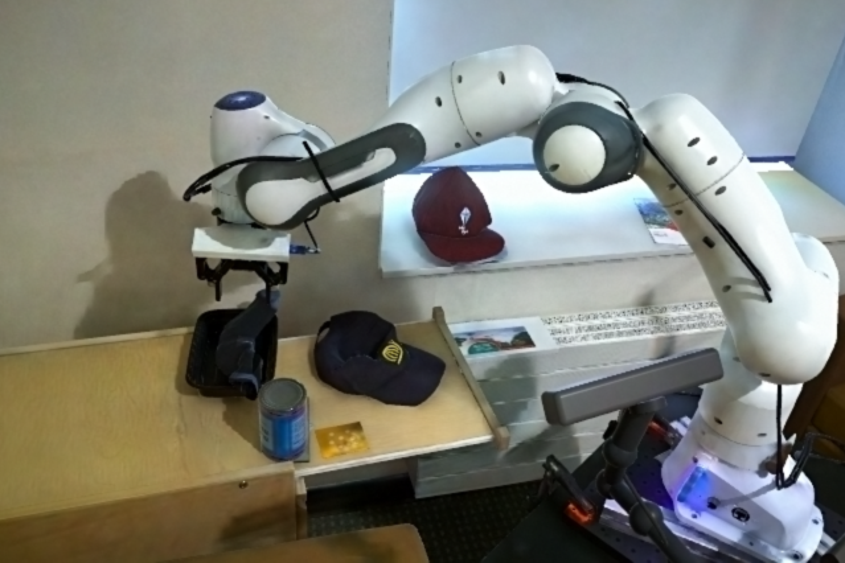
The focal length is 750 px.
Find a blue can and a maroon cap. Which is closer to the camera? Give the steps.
Blue can: pixel (284, 446), depth ≈ 118.4 cm
Maroon cap: pixel (452, 214), depth ≈ 164.7 cm
Depths: 118.4 < 164.7
Closer: blue can
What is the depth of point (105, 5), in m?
1.187
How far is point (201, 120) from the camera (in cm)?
133.0
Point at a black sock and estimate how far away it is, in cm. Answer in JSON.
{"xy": [240, 374], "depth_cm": 124.5}
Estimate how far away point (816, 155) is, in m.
2.114
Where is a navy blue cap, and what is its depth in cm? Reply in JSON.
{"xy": [370, 364], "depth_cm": 138.7}
